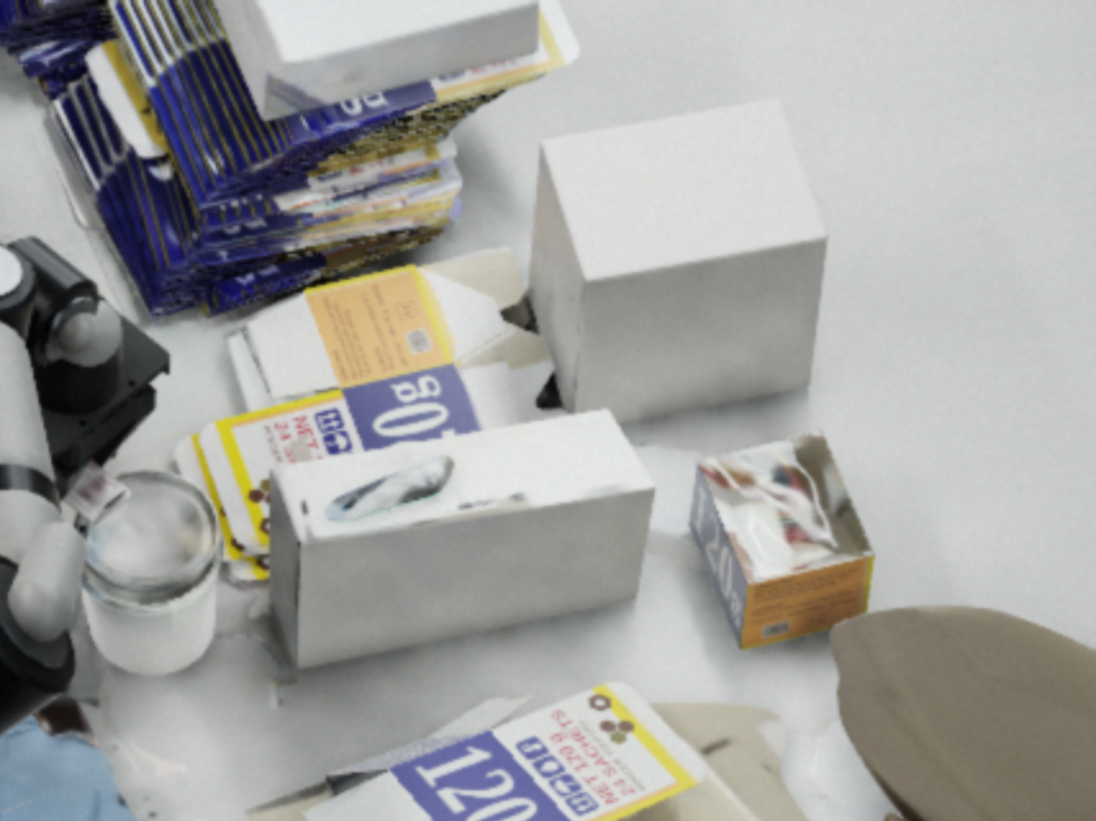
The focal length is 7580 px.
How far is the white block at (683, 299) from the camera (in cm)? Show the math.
Actual span: about 18.3 cm
Edge pixels: (651, 121), (703, 407)
Span in the image = sqrt((703 - 651)^2 + (407 - 121)^2) = 291 px
Distance = focal length * actual span / span in the image = 7580 * 18.3 / 291 = 476.7 cm
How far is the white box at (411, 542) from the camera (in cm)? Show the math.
Actual span: about 23.1 cm
Edge pixels: (269, 571), (654, 494)
Span in the image = sqrt((654 - 269)^2 + (571 - 494)^2) = 393 px
Distance = focal length * actual span / span in the image = 7580 * 23.1 / 393 = 445.5 cm
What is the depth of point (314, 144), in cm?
457.0
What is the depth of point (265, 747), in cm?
445.4
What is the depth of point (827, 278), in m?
4.652
